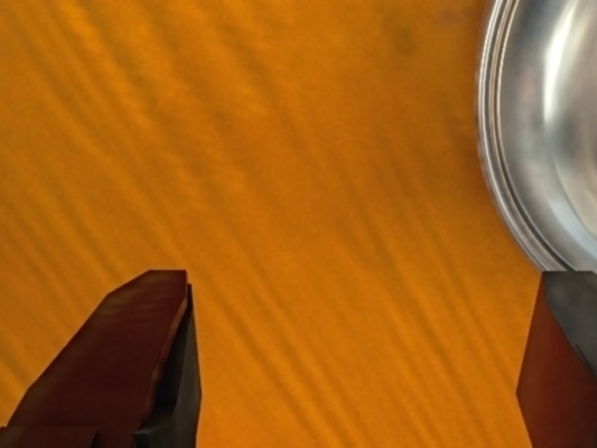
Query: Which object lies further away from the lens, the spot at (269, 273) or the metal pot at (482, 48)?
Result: Probably the spot at (269, 273).
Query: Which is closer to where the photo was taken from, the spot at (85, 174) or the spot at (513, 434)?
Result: The spot at (85, 174) is closer.
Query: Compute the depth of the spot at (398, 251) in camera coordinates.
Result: Maybe 16.7 centimetres.
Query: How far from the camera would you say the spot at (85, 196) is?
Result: Somewhere near 16.0 centimetres.
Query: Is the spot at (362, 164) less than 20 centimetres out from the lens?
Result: yes
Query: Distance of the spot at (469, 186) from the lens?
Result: That's 16.1 centimetres.
